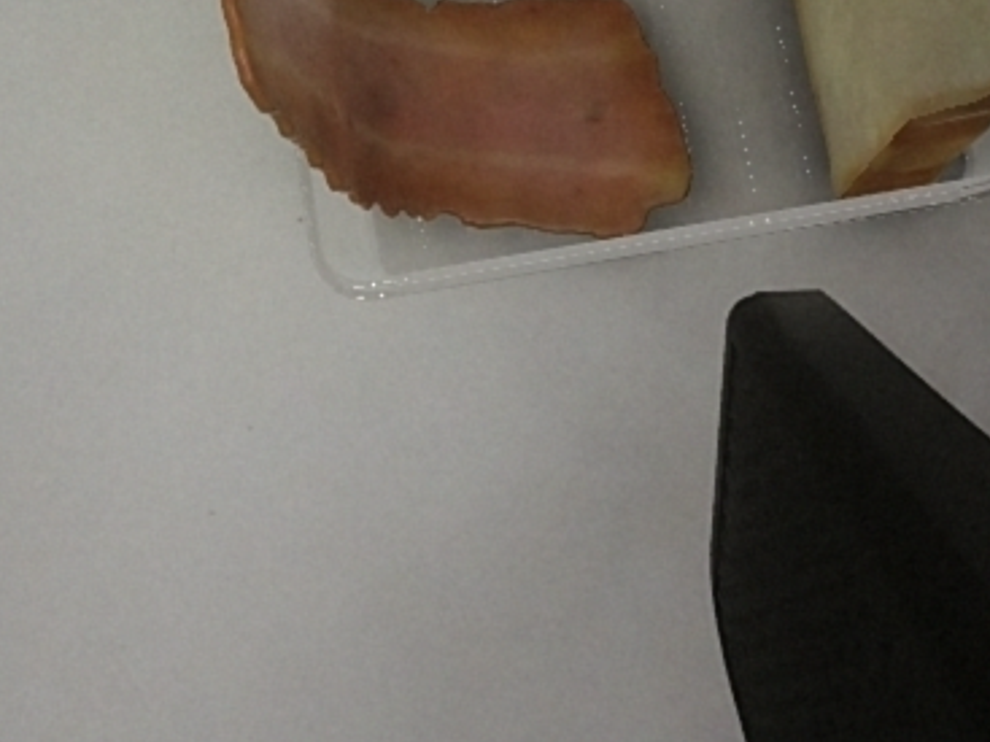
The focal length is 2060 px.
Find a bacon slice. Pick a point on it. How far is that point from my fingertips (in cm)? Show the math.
Where the fingertips would meet: at (344, 442), depth ≈ 12.6 cm
Bacon slice: at (489, 130), depth ≈ 41.5 cm
Forward = object depth - fingertip depth = 41.5 - 12.6 = 28.9 cm
Right of the fingertips ≈ 3.4 cm
Down from the fingertips ≈ -1.7 cm
Total distance = sqrt(forward^2 + right^2 + down^2) = sqrt(28.9^2 + 3.4^2 + (-1.7)^2) = 29.1 cm
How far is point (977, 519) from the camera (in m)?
0.094
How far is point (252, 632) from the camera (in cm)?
40.9
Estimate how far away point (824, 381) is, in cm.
10.9
